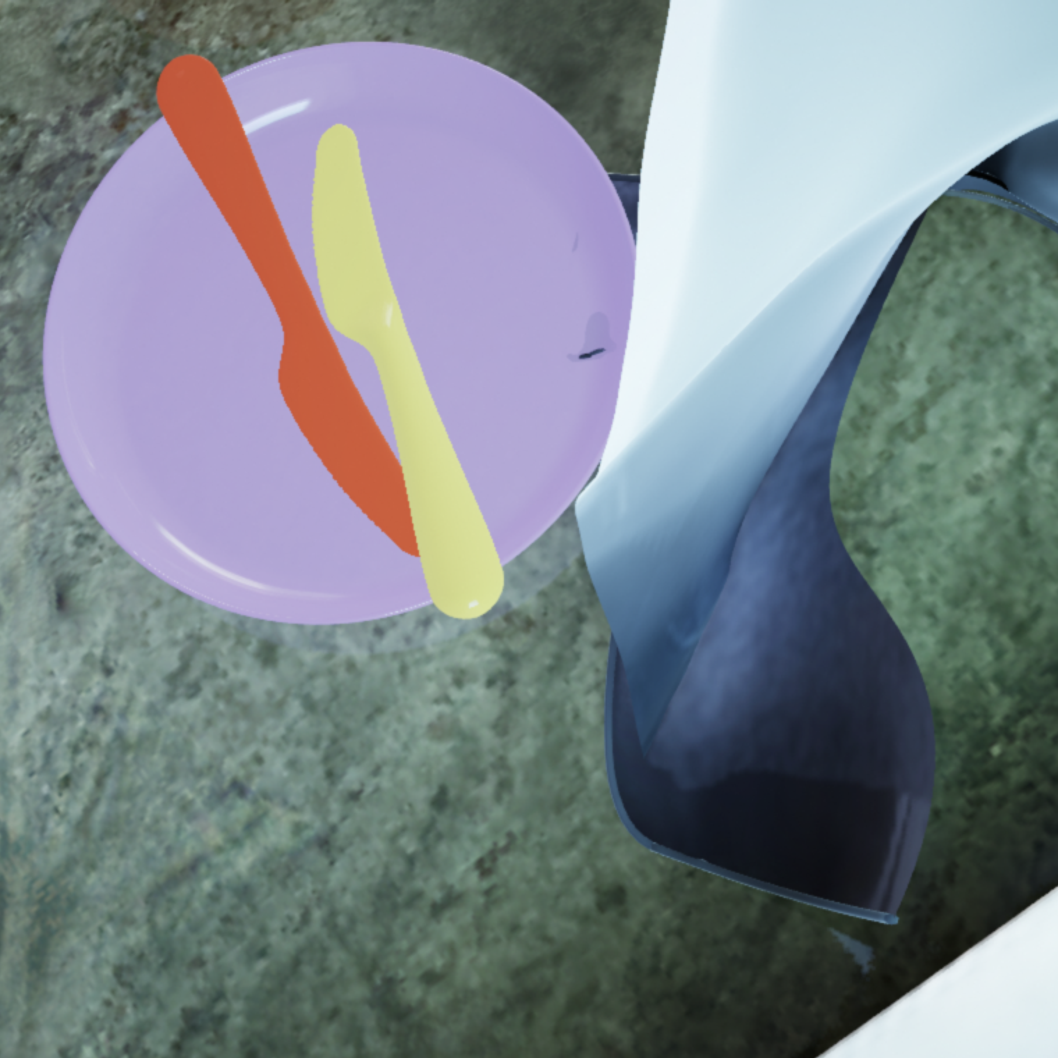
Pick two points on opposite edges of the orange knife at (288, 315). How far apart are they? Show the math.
True size ≈ 16.6 cm
Edge pixels: (170, 61), (393, 541)
Size in the image = sqrt((393 - 170)^2 + (541 - 61)^2) = 529 px
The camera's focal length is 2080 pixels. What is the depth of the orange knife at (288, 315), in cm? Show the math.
Distance = focal length * true size / size in the image = 2080 * 16.6 / 529 = 65.3 cm
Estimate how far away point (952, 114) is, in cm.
34.0
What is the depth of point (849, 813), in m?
0.528
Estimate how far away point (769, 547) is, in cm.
58.1
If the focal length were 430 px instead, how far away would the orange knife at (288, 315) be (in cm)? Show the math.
Distance = focal length * true size / size in the image = 430 * 16.6 / 529 = 13.5 cm
